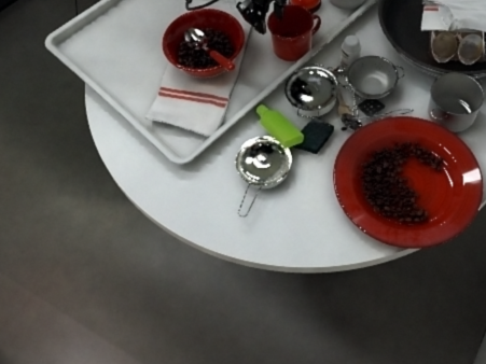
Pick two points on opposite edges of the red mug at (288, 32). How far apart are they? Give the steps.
True size ≈ 11.0 cm
Edges: (279, 57), (300, 6)
Size in pixels = √((300 - 279)² + (57 - 6)²) = 55 px
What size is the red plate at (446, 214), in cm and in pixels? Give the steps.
True size ≈ 25.8 cm
Edges: (332, 182), (482, 182)
Size in pixels = 482 - 332 = 150 px
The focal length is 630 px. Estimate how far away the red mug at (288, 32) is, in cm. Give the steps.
Distance from the camera = focal length · true size / size in pixels = 630 · 11.0 / 55 = 126.0 cm
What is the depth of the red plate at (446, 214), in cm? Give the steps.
Distance from the camera = focal length · true size / size in pixels = 630 · 25.8 / 150 = 108.4 cm
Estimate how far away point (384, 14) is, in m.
1.297
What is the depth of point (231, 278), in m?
1.790
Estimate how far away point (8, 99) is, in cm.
218.0
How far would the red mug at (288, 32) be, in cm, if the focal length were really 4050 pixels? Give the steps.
Distance from the camera = focal length · true size / size in pixels = 4050 · 11.0 / 55 = 810.0 cm
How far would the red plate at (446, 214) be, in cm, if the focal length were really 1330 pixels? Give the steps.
Distance from the camera = focal length · true size / size in pixels = 1330 · 25.8 / 150 = 228.8 cm
